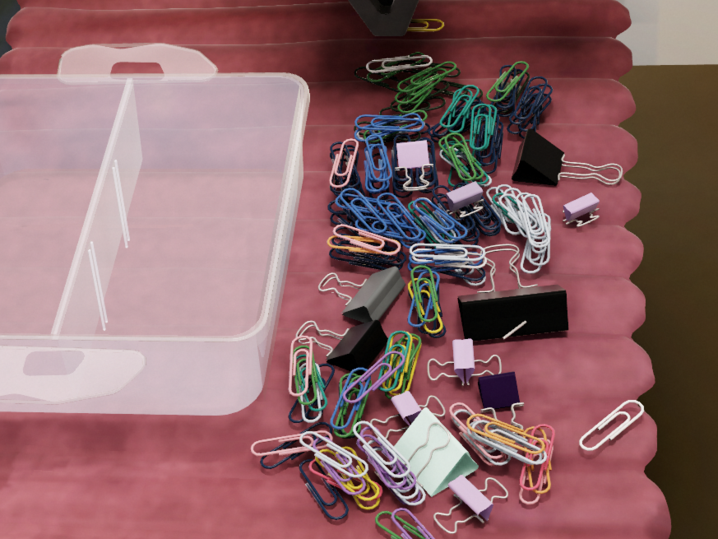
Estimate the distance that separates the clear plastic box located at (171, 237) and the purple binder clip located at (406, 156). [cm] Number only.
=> 10.1
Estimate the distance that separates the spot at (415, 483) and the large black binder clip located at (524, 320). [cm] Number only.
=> 8.4
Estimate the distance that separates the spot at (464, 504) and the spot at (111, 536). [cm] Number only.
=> 12.2
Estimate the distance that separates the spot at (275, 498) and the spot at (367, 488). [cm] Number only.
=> 3.2
